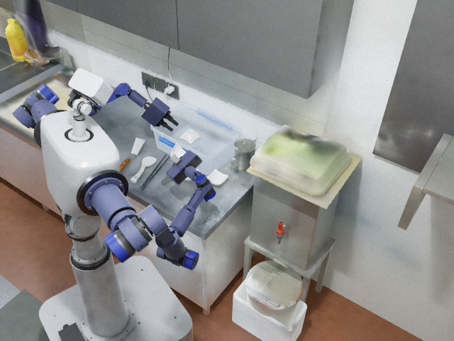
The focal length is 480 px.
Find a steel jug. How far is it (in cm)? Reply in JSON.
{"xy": [242, 153], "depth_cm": 228.8}
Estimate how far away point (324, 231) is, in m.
2.277
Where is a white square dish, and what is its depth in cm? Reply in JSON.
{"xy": [215, 180], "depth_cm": 230.7}
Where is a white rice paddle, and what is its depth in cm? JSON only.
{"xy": [150, 160], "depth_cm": 239.7}
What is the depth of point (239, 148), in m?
2.286
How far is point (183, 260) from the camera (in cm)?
167.2
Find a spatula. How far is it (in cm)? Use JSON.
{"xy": [136, 145], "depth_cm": 245.9}
